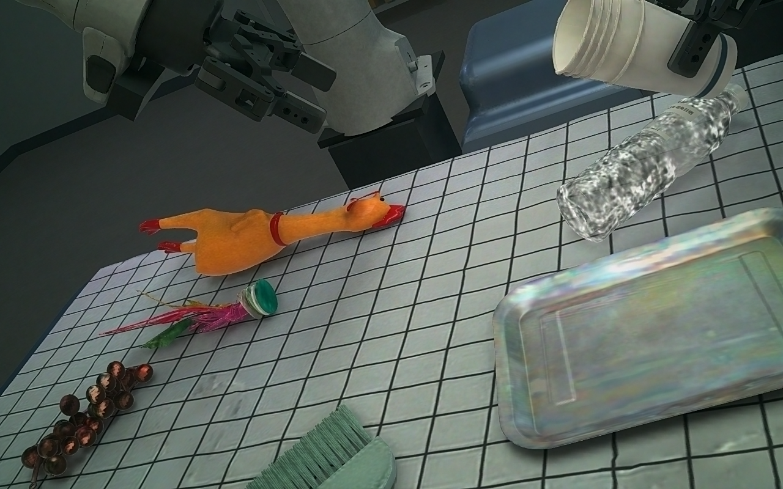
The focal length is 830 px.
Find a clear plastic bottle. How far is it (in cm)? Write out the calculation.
Position in the image: (687, 140)
Opposite edges: (567, 223), (735, 99)
Size in pixels = √((735 − 567)² + (223 − 99)²) = 209 px
Actual size ≈ 19.8 cm
Depth = focal length × actual size / size in pixels = 830 × 19.8 / 209 = 78.6 cm
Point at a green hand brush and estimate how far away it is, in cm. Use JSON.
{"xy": [375, 471], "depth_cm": 61.1}
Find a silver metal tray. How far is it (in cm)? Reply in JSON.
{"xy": [625, 323], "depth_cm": 63.4}
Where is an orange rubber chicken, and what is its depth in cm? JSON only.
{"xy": [244, 249], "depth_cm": 96.0}
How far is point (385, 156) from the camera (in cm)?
120.0
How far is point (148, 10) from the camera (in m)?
0.65
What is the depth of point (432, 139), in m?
1.21
